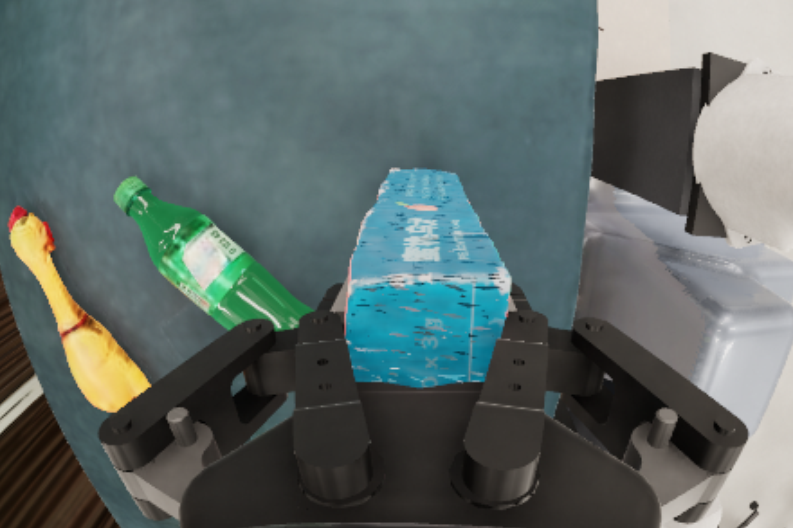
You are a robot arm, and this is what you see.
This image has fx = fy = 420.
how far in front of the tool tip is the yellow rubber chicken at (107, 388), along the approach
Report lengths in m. 0.139
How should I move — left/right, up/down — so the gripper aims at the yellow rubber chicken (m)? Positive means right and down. (-0.344, +0.181)
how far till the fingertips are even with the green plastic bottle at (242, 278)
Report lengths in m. 0.148
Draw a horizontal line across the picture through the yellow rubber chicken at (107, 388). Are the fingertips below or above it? above
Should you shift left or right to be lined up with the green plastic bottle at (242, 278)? left
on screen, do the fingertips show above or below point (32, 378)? above
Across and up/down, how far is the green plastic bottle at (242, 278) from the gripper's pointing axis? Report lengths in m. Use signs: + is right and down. (-0.146, +0.053)
